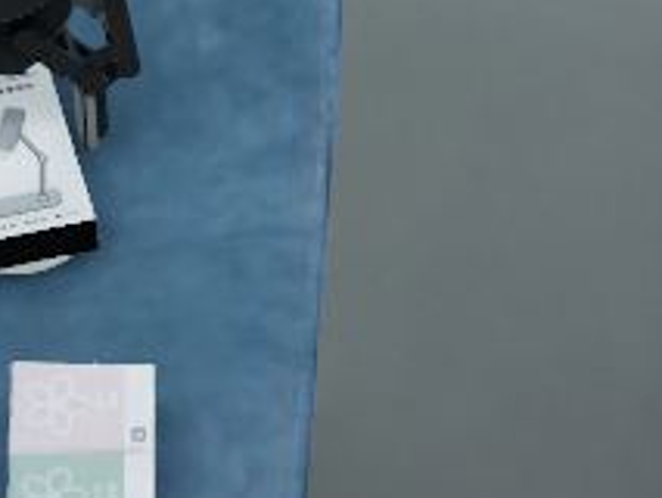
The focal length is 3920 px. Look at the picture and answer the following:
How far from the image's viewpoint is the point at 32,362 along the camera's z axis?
192.7 centimetres

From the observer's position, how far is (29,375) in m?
1.922

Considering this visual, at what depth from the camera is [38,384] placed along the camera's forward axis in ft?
6.295

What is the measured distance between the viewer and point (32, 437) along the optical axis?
1.900 m

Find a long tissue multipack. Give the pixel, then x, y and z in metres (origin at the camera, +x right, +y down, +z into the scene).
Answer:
(85, 490), at (-0.118, 0.115, 1.882)

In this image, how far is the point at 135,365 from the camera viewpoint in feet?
6.325

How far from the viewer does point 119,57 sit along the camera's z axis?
199.6 cm

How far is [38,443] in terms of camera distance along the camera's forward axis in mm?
1898

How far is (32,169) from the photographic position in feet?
6.638
